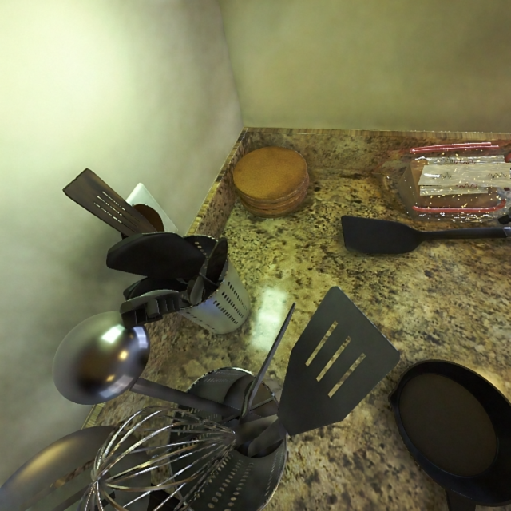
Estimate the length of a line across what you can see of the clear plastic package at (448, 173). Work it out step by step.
Physical size ≈ 15.7 cm
Edge pixels: (448, 144), (448, 222)
Size in the image = 222 − 144 = 78 px
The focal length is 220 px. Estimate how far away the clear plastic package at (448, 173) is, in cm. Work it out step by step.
Distance from the camera = focal length × physical size / size in the image = 220 × 15.7 / 78 = 44.3 cm
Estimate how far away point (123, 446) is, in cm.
19.1
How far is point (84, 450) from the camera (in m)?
0.182
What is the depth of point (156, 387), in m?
0.202
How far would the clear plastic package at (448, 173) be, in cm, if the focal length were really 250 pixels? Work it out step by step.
Distance from the camera = focal length × physical size / size in the image = 250 × 15.7 / 78 = 50.3 cm
